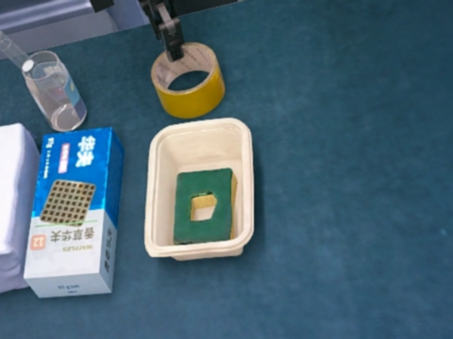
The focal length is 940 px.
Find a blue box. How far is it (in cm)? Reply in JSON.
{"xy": [79, 212], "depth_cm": 113.7}
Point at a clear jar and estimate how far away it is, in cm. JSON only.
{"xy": [66, 98], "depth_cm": 123.7}
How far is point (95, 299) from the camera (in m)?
1.123
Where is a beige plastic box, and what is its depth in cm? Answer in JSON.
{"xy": [189, 152], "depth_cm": 118.7}
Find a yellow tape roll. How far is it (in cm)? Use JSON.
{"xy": [203, 102], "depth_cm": 122.9}
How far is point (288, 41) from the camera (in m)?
1.288
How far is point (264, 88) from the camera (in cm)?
125.0
